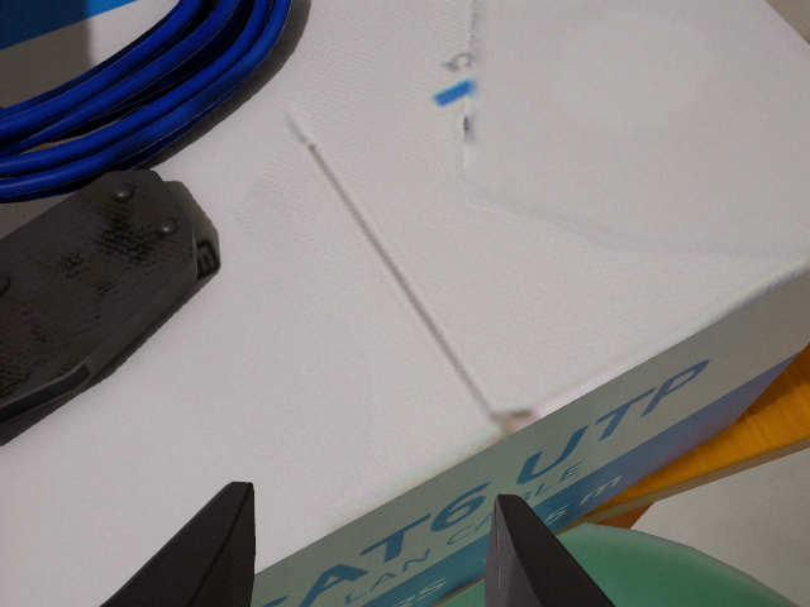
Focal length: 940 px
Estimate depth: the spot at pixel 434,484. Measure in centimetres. Depth: 29.5 centimetres.
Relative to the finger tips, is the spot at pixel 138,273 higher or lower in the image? The spot at pixel 138,273 is higher in the image.
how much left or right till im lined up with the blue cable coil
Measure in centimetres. 8.1 centimetres to the left, roughly.
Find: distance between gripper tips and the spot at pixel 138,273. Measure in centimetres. Looks like 20.0 centimetres.
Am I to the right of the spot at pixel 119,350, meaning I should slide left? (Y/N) Y
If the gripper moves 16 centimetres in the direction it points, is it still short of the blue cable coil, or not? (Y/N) Y
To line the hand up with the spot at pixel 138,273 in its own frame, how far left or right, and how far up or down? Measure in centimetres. Aligning the claw with the spot at pixel 138,273 in the gripper's frame takes 8.0 centimetres to the left and 5.6 centimetres down.
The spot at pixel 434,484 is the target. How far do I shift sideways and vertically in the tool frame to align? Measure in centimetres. To line the gripper up with the spot at pixel 434,484 in its own frame, it should move 1.3 centimetres to the right and 11.3 centimetres down.
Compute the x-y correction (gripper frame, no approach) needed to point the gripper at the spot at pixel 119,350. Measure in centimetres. It's 8.6 centimetres to the left and 7.7 centimetres down.
